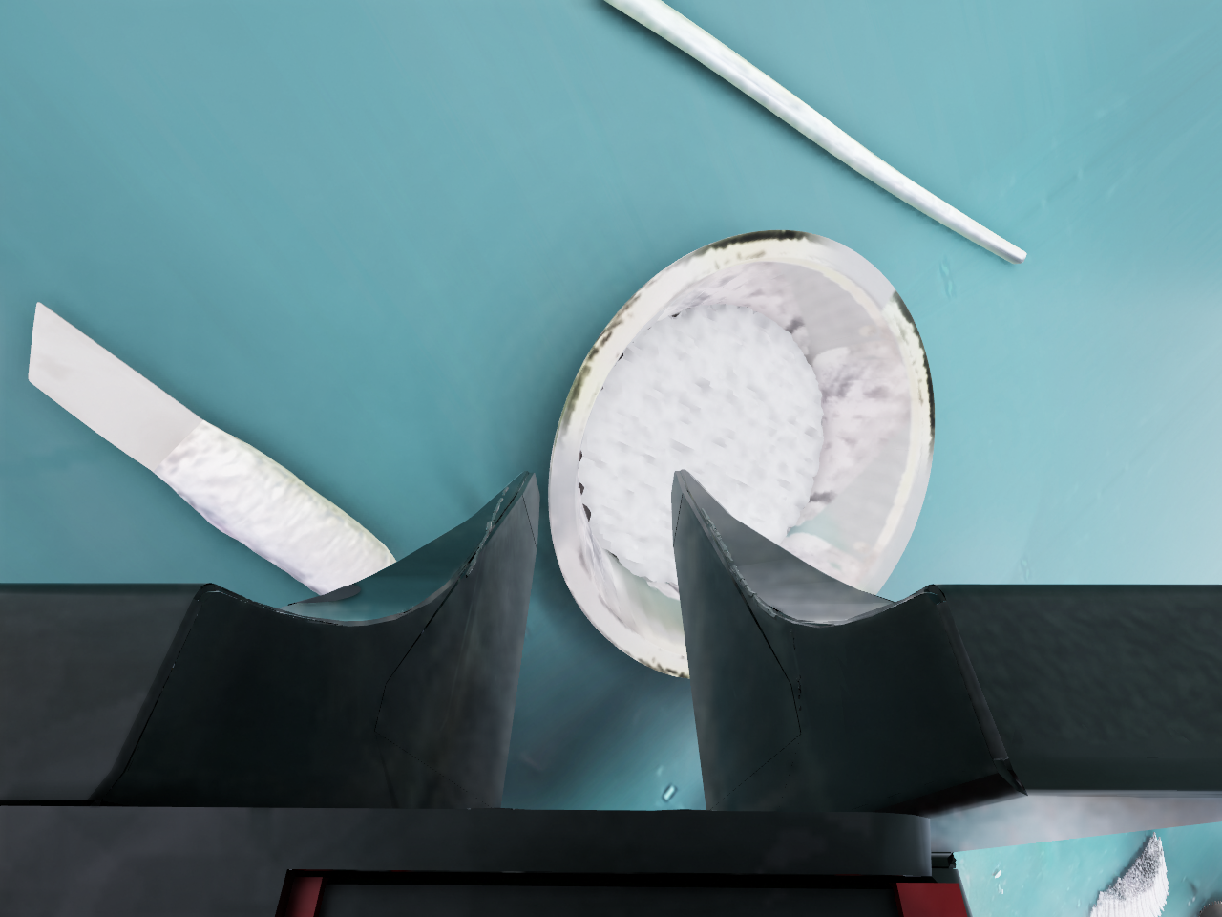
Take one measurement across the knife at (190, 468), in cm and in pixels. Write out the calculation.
True size: about 1.9 cm
Edge pixels: (176, 491), (218, 429)
Size in the image = sqrt((218 - 176)^2 + (491 - 429)^2) = 75 px
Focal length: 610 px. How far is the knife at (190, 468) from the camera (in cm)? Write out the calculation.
Depth = focal length * true size / size in the image = 610 * 1.9 / 75 = 15.5 cm
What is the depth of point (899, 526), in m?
0.212
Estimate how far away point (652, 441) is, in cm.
19.9
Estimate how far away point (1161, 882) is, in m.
0.466
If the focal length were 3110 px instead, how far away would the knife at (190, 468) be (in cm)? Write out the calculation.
Depth = focal length * true size / size in the image = 3110 * 1.9 / 75 = 78.8 cm
